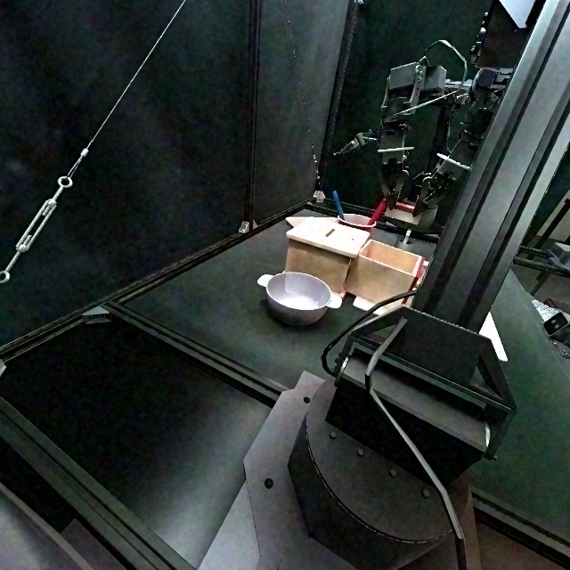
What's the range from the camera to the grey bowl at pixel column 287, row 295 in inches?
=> 20.2
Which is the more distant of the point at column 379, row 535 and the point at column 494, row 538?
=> point at column 494, row 538
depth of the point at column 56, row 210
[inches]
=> 13.7
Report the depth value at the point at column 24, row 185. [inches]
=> 12.2
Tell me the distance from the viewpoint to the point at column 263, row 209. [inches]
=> 33.9
